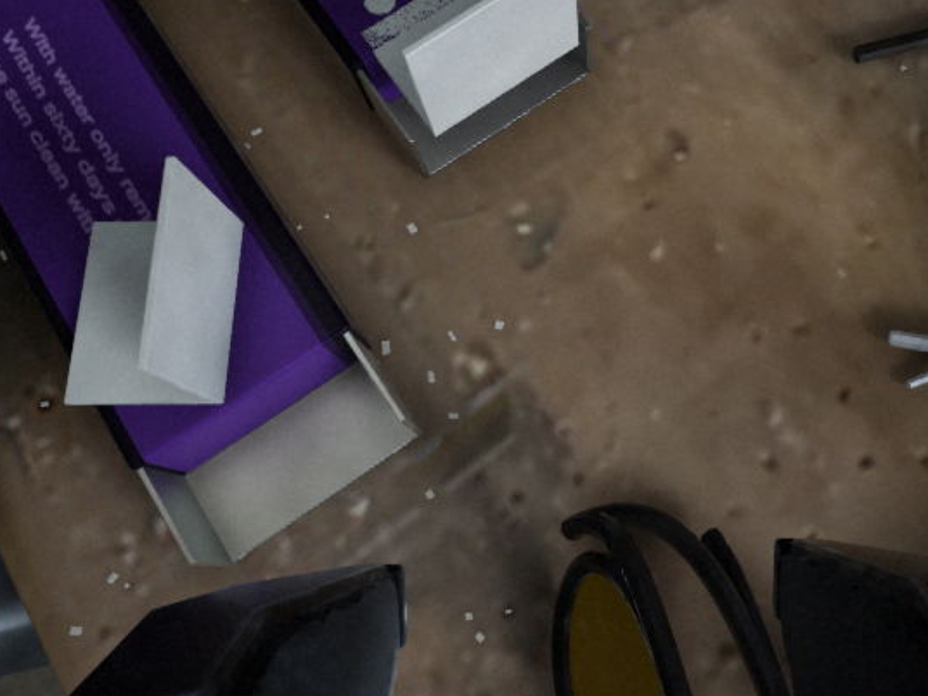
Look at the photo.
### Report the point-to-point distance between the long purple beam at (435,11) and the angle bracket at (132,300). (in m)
I get 0.098 meters.

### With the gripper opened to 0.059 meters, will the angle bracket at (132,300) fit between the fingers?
yep

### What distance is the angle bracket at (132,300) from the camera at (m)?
I'd estimate 0.197 meters.

